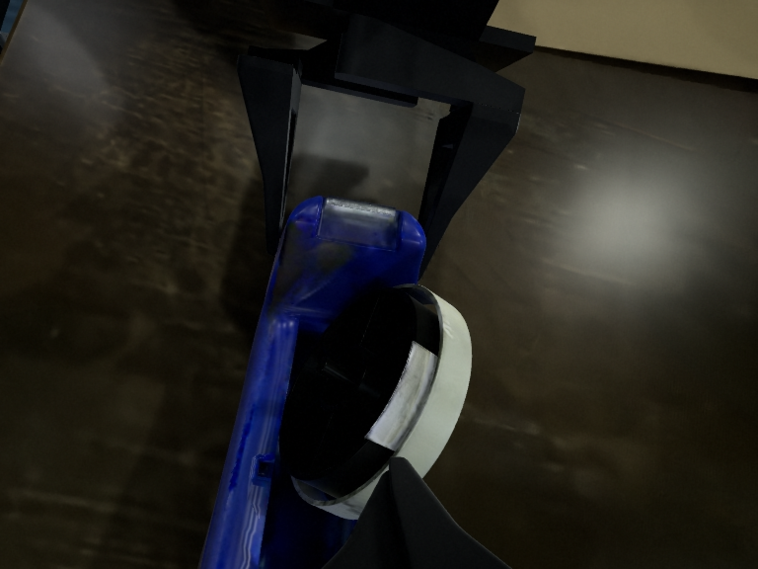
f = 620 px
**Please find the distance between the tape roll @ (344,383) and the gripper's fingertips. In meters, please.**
0.096 m in a straight line.

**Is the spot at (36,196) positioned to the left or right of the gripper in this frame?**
It's left for the spot at (36,196).

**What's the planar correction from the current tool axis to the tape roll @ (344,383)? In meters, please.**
It's 0.014 m to the left and 0.029 m down.

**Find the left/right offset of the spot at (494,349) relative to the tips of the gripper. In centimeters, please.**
It comes to 5.9 cm to the right.

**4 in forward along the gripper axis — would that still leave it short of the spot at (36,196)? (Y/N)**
Y

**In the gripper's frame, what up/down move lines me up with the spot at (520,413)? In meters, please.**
The up/down offset of the spot at (520,413) from the tool axis, in the gripper frame, is 0.103 m down.

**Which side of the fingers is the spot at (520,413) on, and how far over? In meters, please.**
It's 0.071 m to the right.

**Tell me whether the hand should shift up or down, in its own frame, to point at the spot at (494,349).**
In the gripper's frame, the vertical direction toward the spot at (494,349) is down.

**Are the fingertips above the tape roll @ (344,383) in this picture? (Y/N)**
N.

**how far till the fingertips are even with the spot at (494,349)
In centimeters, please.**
The spot at (494,349): 20.4 cm.

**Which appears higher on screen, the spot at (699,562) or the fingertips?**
In the image, the fingertips appear higher than the spot at (699,562).

